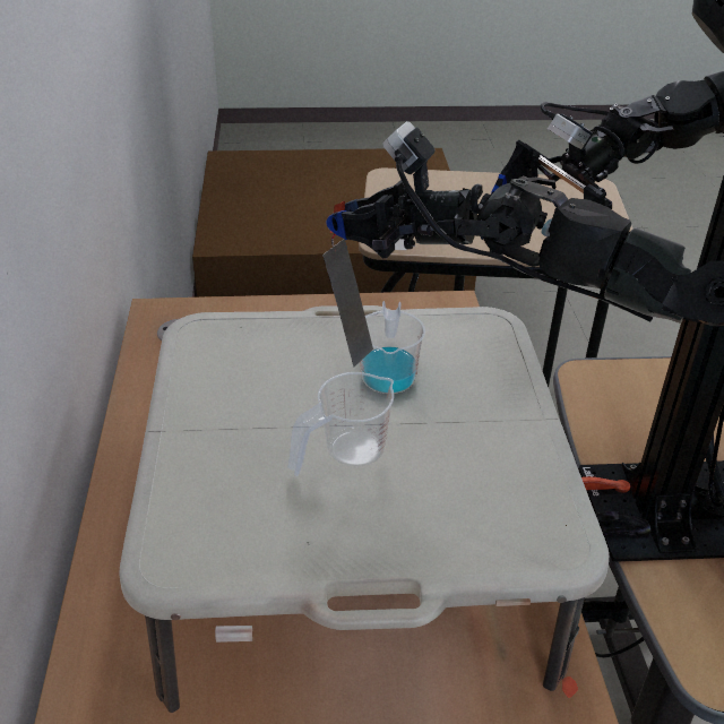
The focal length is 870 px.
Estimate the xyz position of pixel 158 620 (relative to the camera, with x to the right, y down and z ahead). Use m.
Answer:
(-0.218, 0.278, 0.938)

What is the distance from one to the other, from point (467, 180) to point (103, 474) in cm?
130.8

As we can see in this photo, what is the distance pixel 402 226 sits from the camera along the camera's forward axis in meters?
0.906

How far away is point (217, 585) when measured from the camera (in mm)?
936

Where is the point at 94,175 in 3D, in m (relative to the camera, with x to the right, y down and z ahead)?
(-0.480, -0.334, 1.566)

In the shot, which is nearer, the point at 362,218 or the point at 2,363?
the point at 362,218

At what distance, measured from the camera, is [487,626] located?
116.2cm

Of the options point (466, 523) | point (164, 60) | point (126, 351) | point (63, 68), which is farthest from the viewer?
point (164, 60)

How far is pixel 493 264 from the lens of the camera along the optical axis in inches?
77.67

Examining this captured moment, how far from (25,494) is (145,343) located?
0.566 m

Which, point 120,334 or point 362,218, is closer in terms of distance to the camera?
point 362,218

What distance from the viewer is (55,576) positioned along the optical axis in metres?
1.247

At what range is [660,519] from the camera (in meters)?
1.285

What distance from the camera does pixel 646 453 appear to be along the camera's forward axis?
1277mm

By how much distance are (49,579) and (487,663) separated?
23.94 inches

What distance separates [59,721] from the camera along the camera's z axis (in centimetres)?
104.3

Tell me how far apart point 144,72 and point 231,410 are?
1.294 meters
